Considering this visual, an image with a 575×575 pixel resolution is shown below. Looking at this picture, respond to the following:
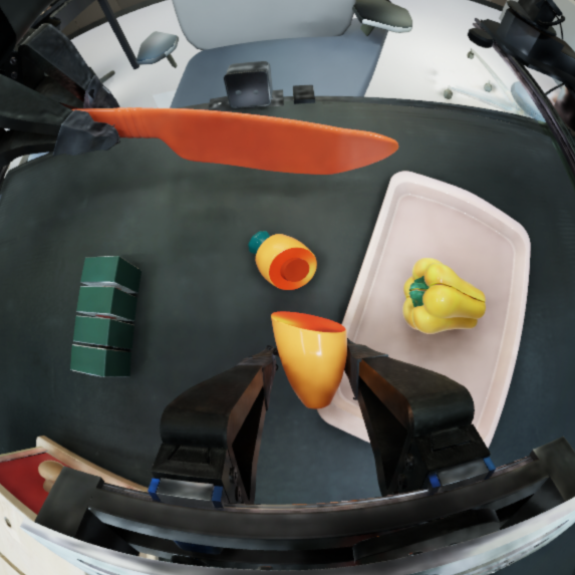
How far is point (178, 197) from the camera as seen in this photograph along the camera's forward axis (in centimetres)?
25.4

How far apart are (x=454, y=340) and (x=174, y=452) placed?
8.32 inches

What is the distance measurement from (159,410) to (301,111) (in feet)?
1.02

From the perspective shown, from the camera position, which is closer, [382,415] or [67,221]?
[382,415]

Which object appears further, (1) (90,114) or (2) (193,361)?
(2) (193,361)

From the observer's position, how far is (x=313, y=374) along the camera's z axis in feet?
0.39

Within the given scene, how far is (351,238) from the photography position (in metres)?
0.23

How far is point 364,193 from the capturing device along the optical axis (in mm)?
242

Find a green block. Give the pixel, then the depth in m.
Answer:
(116, 302), 0.199 m

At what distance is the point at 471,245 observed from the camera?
0.728 ft

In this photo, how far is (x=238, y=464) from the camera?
0.10 m

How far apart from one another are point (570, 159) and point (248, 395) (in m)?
0.47

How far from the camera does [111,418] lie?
208mm

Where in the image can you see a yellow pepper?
[434,275]

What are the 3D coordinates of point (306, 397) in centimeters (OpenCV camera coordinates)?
(0.8, 4.8, 12.3)

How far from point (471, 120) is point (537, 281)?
19.8 centimetres

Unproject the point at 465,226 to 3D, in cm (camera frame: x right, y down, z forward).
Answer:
(15.7, -5.5, 22.6)

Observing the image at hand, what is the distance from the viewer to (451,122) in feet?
0.86

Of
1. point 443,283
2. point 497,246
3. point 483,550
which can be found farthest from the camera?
point 497,246
